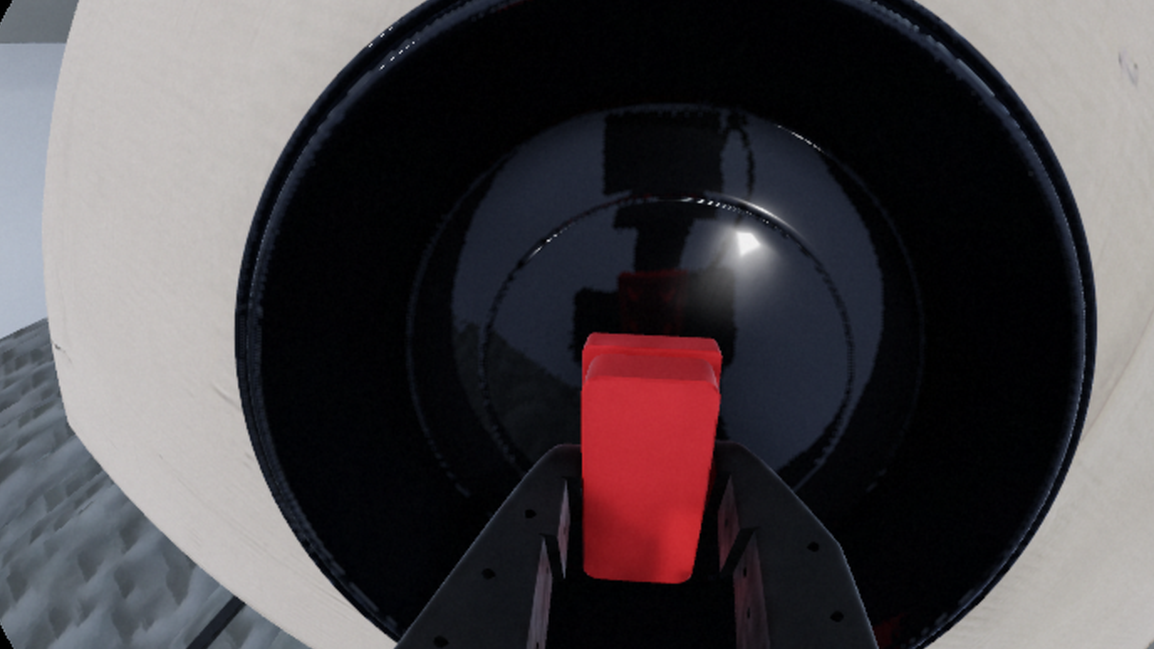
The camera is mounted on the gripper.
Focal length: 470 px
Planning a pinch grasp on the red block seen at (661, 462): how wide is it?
1.7 cm
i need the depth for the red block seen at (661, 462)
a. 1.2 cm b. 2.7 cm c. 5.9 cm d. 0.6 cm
c
